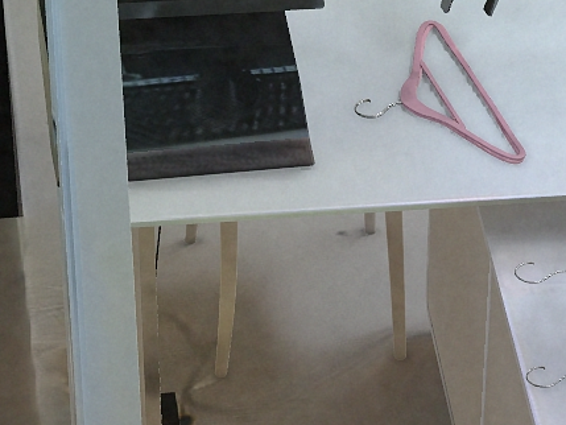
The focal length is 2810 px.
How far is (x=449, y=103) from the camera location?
14.795 ft

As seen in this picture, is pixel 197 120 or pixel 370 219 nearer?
pixel 197 120

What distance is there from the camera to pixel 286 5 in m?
4.459

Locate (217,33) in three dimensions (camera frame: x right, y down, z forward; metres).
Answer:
(-0.106, -0.287, 4.511)

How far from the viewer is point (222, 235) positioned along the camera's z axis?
4.963 m

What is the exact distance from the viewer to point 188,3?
4.444 m

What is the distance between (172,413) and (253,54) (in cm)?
83.2

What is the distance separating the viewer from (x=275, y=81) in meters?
4.414

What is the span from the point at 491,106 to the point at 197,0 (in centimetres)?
50.2

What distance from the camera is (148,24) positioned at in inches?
178.31

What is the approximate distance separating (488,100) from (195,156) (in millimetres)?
506

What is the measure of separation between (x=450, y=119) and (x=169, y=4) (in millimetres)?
483

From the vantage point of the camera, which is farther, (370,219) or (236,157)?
(370,219)

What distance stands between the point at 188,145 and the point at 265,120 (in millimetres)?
131

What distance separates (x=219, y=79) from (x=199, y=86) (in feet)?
0.116

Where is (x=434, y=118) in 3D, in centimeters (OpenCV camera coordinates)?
(24.2, -15.1, 448.0)

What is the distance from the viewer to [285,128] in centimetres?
436.1

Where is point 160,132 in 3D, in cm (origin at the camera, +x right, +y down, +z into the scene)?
(-19.0, -12.4, 434.6)

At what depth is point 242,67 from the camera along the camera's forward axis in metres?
4.440

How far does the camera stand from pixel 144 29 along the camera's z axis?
451.8 centimetres

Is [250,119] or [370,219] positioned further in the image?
[370,219]
